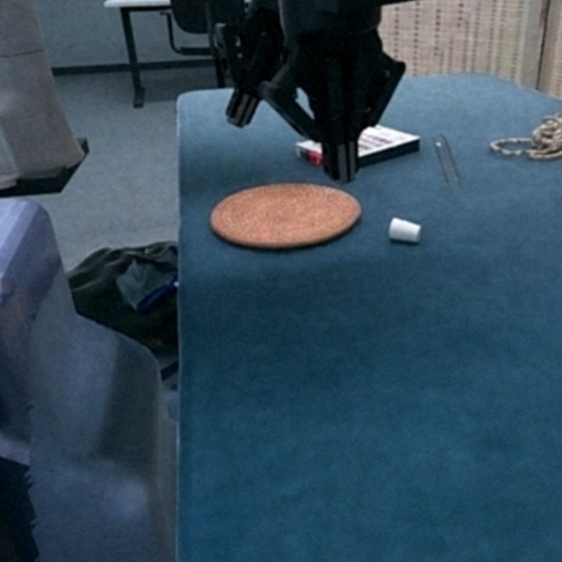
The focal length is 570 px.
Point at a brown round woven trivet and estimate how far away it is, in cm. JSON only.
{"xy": [330, 207], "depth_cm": 61.2}
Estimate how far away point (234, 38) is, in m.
0.62
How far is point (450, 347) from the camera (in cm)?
40.2
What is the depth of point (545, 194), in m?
0.66
